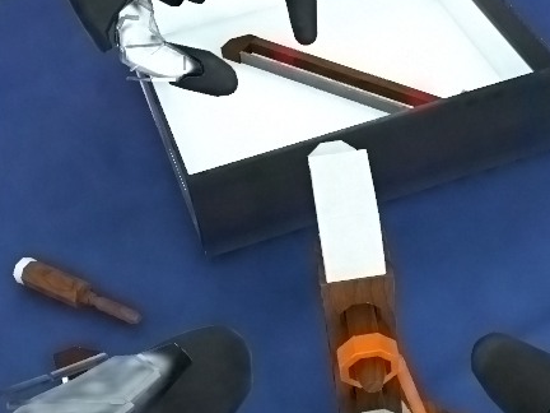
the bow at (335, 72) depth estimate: 73.1 cm
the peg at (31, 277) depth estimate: 62.2 cm
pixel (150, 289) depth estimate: 62.0 cm
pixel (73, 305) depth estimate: 61.1 cm
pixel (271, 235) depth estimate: 63.4 cm
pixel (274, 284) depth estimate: 60.9 cm
